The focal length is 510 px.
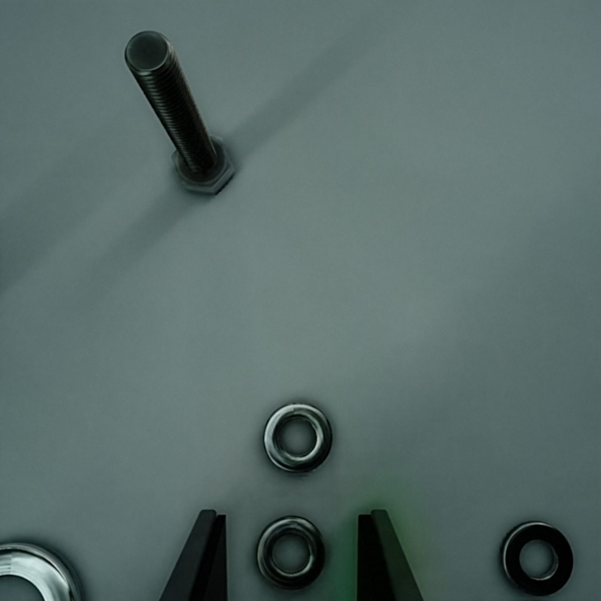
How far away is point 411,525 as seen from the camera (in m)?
0.146

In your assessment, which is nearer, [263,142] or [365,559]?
[365,559]

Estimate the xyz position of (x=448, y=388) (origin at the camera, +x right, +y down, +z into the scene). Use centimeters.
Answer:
(4.3, 2.6, 15.1)

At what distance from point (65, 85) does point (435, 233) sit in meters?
0.124

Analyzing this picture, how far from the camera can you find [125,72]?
6.37 inches

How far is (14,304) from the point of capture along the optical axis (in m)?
0.153

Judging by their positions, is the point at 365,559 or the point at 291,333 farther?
the point at 291,333

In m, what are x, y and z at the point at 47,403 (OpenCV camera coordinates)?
(-0.074, 0.030, 0.150)

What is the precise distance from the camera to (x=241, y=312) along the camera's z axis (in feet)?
0.503

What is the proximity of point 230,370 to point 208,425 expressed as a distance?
0.056 feet

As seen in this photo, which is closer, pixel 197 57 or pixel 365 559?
pixel 365 559

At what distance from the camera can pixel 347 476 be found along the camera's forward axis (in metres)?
0.148

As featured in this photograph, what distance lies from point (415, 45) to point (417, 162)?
39 millimetres

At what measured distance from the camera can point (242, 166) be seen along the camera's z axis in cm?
15.8

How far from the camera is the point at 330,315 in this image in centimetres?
15.3

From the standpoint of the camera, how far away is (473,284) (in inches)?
6.07

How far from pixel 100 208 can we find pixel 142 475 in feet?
0.265
